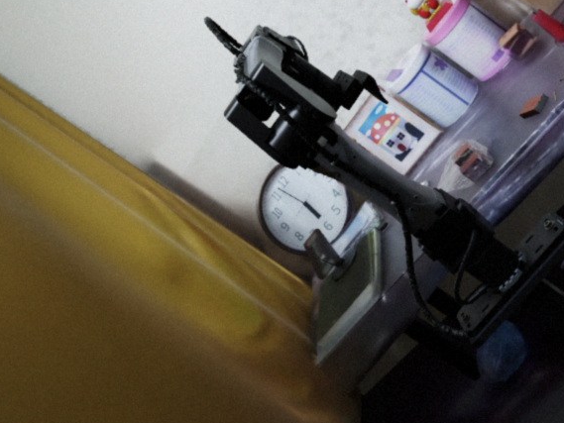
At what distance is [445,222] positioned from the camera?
0.983 m

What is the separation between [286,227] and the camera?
6.358 ft

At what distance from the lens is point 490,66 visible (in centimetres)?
163.3

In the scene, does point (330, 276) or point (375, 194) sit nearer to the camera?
point (375, 194)

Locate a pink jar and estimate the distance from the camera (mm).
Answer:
[473, 46], 1613 mm

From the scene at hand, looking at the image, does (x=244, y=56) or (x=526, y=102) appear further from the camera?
(x=526, y=102)

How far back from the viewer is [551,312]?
3.328 ft

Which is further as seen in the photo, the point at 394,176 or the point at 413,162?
the point at 413,162

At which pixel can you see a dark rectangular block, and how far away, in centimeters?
[319, 256], 167.5 centimeters

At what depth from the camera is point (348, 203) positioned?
6.050 ft

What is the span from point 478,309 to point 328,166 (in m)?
0.309

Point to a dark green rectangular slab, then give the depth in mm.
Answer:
(348, 303), 1486 mm

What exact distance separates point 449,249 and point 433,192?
83mm

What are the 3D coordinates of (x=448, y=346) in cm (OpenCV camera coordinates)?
(40.1, 32.5, 172.2)

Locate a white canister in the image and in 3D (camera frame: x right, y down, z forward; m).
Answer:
[442,103], at (0.374, -0.252, 1.669)

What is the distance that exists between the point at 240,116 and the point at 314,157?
0.371ft

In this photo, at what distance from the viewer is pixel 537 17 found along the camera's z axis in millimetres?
1241

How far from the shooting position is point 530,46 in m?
1.548

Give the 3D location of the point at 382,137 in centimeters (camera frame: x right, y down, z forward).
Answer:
(24.8, -18.5, 176.6)

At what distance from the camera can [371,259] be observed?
60.28 inches

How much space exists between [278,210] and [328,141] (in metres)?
1.013
